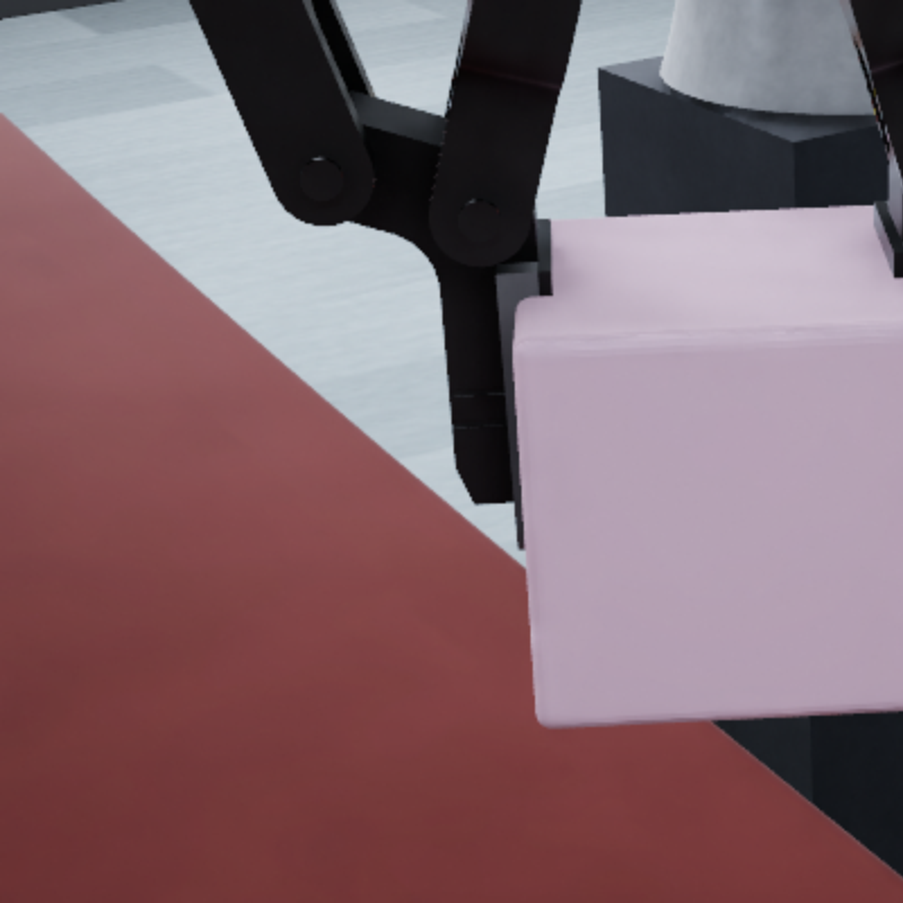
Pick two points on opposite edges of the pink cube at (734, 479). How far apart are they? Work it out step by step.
Physical span ~ 6.7 cm
Edges: (722, 212), (746, 719)
Span in pixels = sqrt((746 - 722)**2 + (719 - 212)**2) = 508 px
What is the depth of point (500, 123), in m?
0.326
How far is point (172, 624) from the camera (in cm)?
61.6
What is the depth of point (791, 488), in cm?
32.8
